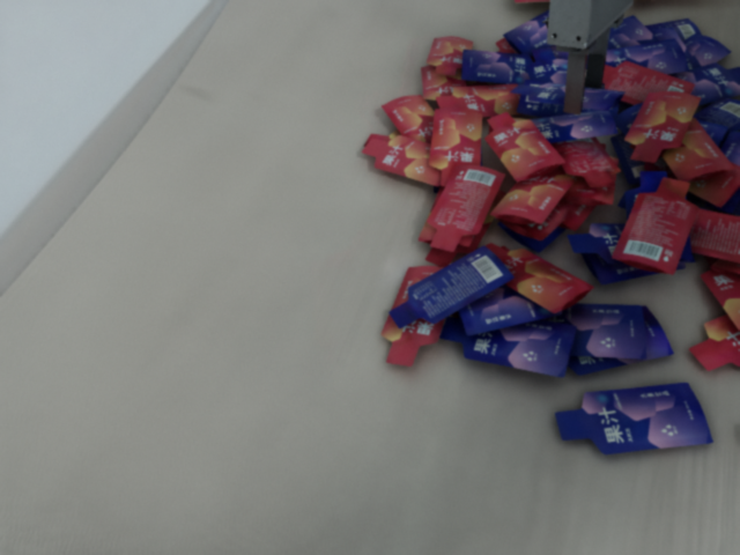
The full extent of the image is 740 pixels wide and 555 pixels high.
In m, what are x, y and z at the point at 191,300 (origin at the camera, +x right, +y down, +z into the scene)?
(-0.214, 0.027, 0.791)

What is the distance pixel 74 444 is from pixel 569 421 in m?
0.501

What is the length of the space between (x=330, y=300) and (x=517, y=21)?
0.641 meters

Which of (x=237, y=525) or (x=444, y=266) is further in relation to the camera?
(x=444, y=266)

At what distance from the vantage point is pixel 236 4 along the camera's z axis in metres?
1.252

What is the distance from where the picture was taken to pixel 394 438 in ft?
2.127

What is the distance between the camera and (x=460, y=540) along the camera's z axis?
22.83 inches

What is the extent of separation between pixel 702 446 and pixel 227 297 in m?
0.527

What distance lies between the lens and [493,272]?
0.714 meters

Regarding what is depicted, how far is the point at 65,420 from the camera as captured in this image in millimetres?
702

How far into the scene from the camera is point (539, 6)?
1.132m

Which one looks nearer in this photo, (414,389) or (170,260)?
(414,389)

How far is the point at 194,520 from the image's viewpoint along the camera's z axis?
0.617 m

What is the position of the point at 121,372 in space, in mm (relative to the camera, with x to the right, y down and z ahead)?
(-276, 106, 734)

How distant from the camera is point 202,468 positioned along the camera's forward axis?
649 mm

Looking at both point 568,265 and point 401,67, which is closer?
point 568,265

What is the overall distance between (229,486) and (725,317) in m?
0.534

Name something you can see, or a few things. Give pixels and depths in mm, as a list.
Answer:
- red pouch (671, 221): 722 mm
- blue pouch (549, 89): 842 mm
